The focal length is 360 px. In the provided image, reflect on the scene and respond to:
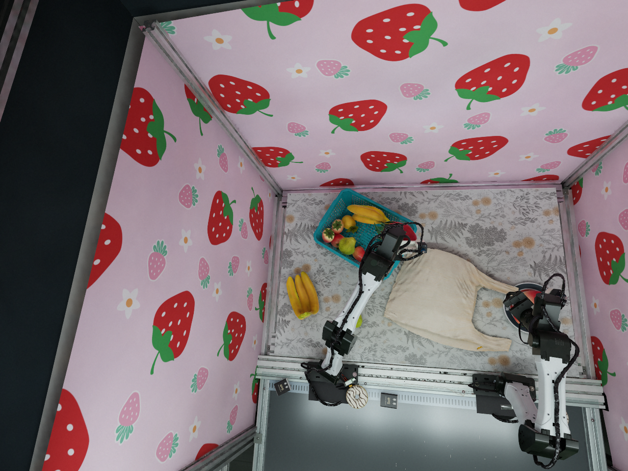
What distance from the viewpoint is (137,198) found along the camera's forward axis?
77.4 centimetres

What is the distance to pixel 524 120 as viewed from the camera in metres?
1.088

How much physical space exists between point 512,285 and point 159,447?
126.3 cm

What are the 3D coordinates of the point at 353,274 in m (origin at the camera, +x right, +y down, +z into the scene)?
(0.165, 0.161, 1.490)

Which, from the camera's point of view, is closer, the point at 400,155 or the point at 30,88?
the point at 30,88

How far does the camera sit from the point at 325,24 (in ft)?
2.580

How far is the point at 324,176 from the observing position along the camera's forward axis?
155.0cm

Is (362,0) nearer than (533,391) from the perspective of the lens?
Yes

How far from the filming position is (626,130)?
3.436 ft

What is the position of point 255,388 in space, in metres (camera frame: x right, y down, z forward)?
(-0.237, 0.622, 1.467)

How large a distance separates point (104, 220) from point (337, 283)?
974 millimetres

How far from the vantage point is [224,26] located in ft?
2.630

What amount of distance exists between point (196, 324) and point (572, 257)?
1.376 metres

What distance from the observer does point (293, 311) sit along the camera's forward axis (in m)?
1.501

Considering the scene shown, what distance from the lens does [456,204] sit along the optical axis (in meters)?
1.480

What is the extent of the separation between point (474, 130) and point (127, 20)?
3.306 ft

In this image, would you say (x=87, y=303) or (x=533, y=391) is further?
(x=533, y=391)
